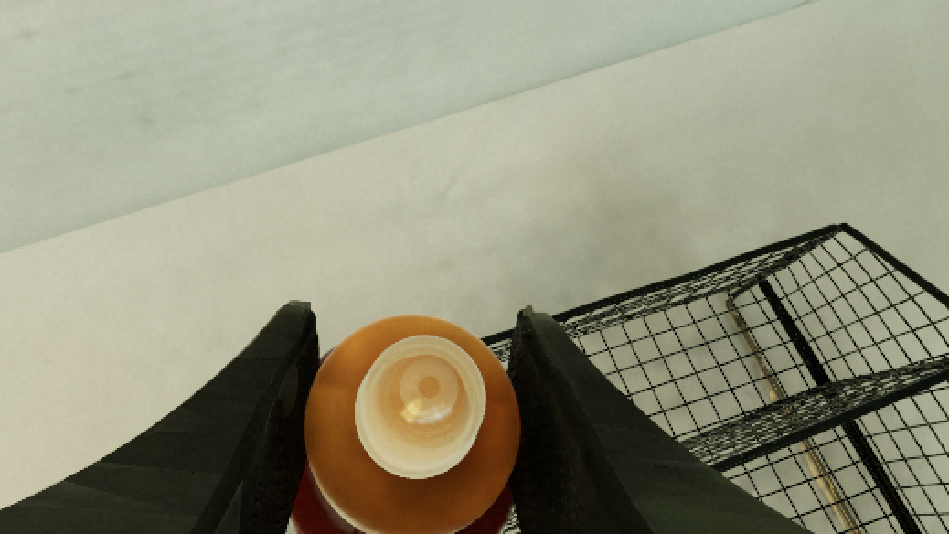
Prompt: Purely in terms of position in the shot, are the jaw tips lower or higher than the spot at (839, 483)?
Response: Higher.

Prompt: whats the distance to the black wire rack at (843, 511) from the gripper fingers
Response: Approximately 36.8cm.

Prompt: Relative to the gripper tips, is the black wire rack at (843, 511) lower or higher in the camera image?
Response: Lower.

